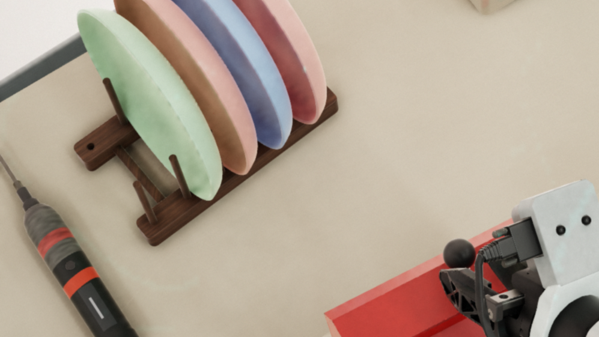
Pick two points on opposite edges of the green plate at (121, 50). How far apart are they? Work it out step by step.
True size ≈ 17.4 cm
Opposite edges: (93, 7), (216, 192)
Size in the image = √((216 − 93)² + (192 − 7)²) = 222 px
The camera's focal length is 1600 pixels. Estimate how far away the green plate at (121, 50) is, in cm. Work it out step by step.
Depth = focal length × true size / size in the image = 1600 × 17.4 / 222 = 125.4 cm
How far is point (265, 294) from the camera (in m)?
1.339
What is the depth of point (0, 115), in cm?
142.4
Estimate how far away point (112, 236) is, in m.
1.368
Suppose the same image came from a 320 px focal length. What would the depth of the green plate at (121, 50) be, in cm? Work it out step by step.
Depth = focal length × true size / size in the image = 320 × 17.4 / 222 = 25.1 cm
